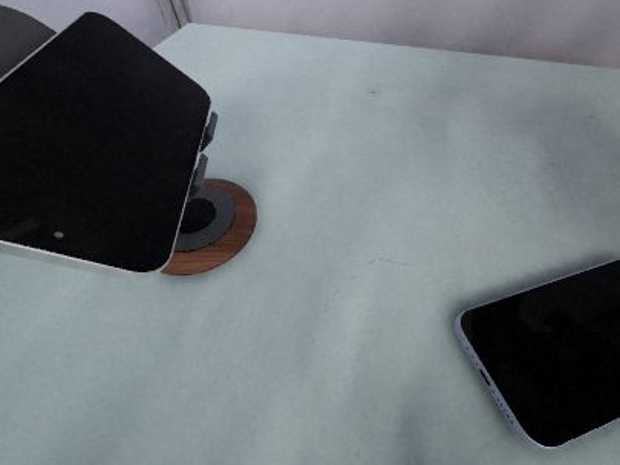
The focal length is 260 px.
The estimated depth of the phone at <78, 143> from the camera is eleven centimetres.
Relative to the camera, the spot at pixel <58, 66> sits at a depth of twelve centimetres.
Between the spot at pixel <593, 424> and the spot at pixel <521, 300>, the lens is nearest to the spot at pixel <593, 424>.
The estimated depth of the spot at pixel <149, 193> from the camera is twelve centimetres.
